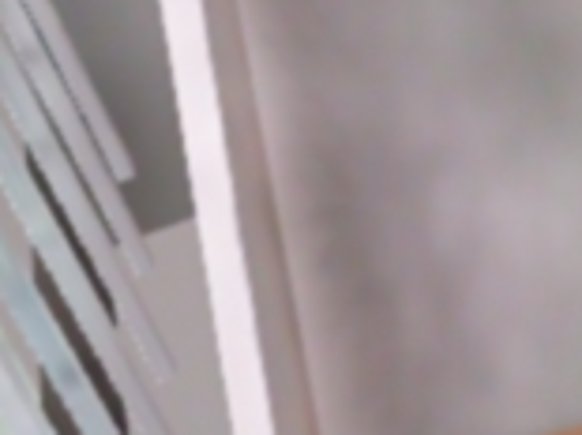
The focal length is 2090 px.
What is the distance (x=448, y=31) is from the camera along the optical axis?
57.53 inches

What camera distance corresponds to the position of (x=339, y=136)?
141.0 cm

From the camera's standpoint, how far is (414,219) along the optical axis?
1315 mm

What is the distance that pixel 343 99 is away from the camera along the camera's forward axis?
144.2 centimetres

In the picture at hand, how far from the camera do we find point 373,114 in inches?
55.77

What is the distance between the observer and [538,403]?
115.5cm

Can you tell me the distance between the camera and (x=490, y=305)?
4.035 ft

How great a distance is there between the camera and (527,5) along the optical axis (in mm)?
1453
